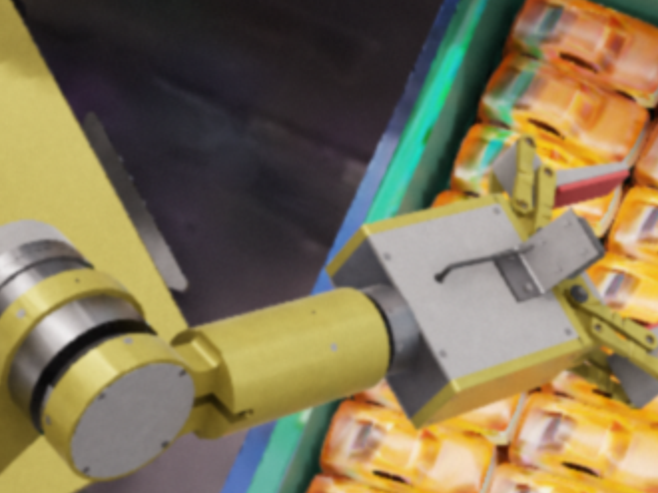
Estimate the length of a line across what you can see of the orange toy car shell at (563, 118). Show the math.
True size ~ 5.3 cm
Edges: (554, 143), (579, 77)
Size in pixels = sqrt((579 - 554)**2 + (143 - 77)**2) = 71 px
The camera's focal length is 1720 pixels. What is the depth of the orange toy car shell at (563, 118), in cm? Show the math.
Distance = focal length * true size / size in pixels = 1720 * 5.3 / 71 = 128.4 cm
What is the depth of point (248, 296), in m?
1.745
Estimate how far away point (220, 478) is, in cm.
171.3
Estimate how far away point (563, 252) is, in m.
0.830
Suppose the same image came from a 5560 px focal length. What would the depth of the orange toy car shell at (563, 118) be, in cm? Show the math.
Distance = focal length * true size / size in pixels = 5560 * 5.3 / 71 = 415.0 cm
